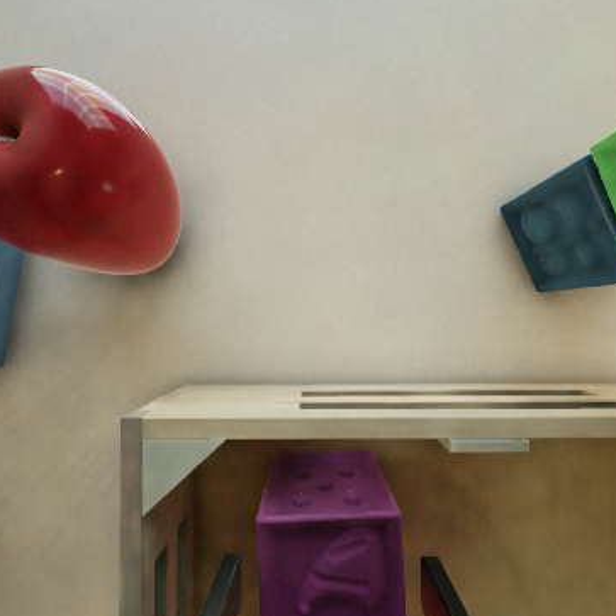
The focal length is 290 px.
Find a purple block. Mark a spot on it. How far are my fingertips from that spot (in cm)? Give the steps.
Where the fingertips would meet: at (328, 559), depth ≈ 12.6 cm
Purple block: at (333, 574), depth ≈ 10.7 cm
Forward = object depth - fingertip depth = 10.7 - 12.6 = -1.9 cm
Right of the fingertips ≈ 0.1 cm
Down from the fingertips ≈ -1.1 cm
Total distance = sqrt(forward^2 + right^2 + down^2) = sqrt((-1.9)^2 + 0.1^2 + (-1.1)^2) = 2.2 cm
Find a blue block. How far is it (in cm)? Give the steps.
Location: (586, 233)
Edge pixels: (544, 180), (595, 286)
Size in the image = sqrt((595 - 544)^2 + (286 - 180)^2) = 118 px
Actual size ≈ 5.4 cm
Depth = focal length * actual size / size in the image = 290 * 5.4 / 118 = 13.3 cm
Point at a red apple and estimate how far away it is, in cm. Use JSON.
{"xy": [24, 146], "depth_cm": 9.2}
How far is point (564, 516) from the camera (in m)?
0.160
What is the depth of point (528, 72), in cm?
16.7
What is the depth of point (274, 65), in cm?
16.7
